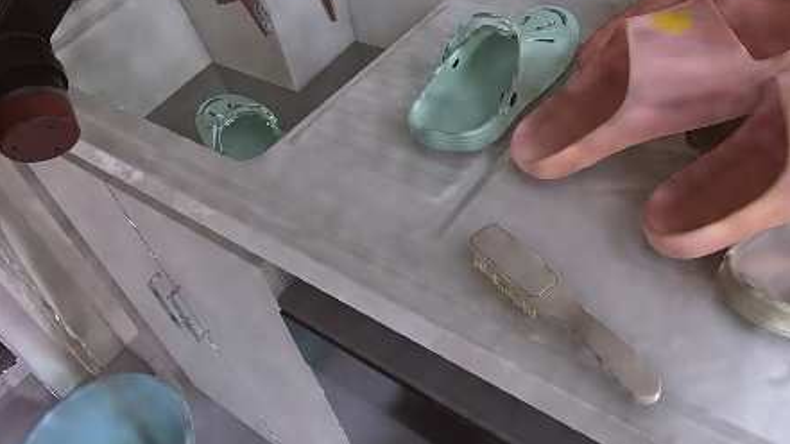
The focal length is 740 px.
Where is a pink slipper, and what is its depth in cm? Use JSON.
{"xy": [597, 117], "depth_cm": 64.7}
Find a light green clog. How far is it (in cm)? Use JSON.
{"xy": [502, 88], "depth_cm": 78.2}
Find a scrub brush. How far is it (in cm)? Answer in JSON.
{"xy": [529, 290], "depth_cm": 56.6}
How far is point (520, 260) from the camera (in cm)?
58.8
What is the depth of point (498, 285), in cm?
60.4
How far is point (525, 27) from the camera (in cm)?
79.3
